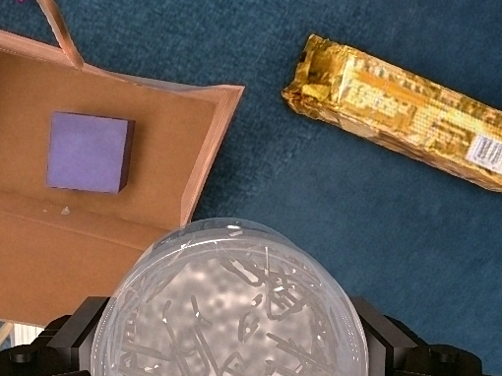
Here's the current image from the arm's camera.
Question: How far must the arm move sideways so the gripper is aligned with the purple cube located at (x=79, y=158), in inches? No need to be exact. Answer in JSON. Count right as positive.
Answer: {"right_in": -3}

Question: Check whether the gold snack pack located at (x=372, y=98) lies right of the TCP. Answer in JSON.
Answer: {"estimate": true}

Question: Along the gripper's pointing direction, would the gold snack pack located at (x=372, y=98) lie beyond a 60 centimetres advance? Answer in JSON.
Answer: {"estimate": false}

